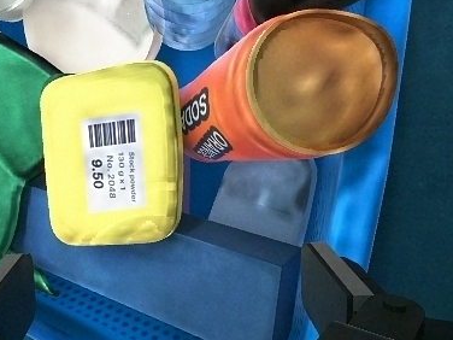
<question>How far left or right of the fingertips is the spot at (217, 244)? Report lengths in mm. Answer in a sentence.</question>
<answer>Relative to the jaws, the side-to-side position of the spot at (217, 244) is 25 millimetres right.</answer>
<question>Is the orange can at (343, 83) within 40 millimetres of the gripper's line of approach?</question>
<answer>No.</answer>
<question>Give the end-effector-frame move to the yellow box at (95, 148), all three parts. Report lengths in mm. Answer in a sentence.</question>
<answer>The move that takes the tool tip to the yellow box at (95, 148), in its own frame, is 38 millimetres left, 24 millimetres up and 92 millimetres forward.</answer>
<question>Per the end effector's camera, does it need to go up or down to point at the spot at (166, 53)? Answer in a sentence.</question>
<answer>In the camera picture, the jaws need to travel toward the spot at (166, 53) by going up.</answer>
